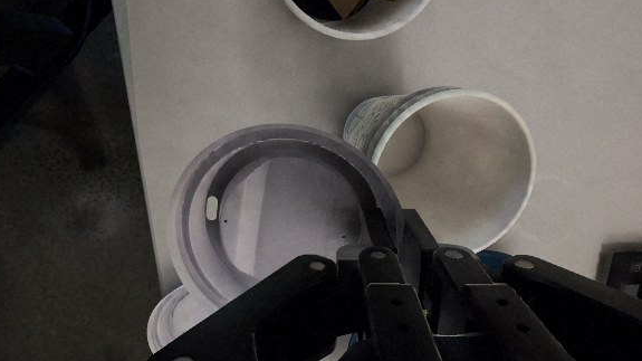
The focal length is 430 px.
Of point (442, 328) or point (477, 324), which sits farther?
point (442, 328)

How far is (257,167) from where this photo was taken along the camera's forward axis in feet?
0.550

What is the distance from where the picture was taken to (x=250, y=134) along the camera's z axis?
158 millimetres

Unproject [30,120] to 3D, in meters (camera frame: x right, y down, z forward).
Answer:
(-0.753, -0.156, 1.084)

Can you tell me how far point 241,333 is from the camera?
0.301 feet

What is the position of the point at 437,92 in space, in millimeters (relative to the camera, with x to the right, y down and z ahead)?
(57, -44, 213)

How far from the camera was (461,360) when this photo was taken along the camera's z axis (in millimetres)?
90

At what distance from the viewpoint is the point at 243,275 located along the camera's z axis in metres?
0.191

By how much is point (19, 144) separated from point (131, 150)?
27.9 cm

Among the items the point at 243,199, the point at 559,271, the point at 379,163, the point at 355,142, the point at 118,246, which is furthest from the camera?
the point at 118,246

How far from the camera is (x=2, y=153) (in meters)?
1.096

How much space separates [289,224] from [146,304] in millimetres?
1269

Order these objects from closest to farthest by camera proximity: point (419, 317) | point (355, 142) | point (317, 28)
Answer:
point (419, 317) → point (317, 28) → point (355, 142)

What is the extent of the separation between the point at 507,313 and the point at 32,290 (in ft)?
4.750

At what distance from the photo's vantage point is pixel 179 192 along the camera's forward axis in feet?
0.532

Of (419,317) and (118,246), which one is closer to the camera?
(419,317)

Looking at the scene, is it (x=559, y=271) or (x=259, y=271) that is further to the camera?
(x=259, y=271)

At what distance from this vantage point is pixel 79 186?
1.151m

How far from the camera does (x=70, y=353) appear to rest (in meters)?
1.286

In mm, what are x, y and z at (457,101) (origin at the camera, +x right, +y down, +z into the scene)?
(75, -44, 237)

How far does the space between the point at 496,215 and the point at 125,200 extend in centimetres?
114.3

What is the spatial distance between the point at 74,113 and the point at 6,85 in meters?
0.184

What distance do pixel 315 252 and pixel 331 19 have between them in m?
0.158
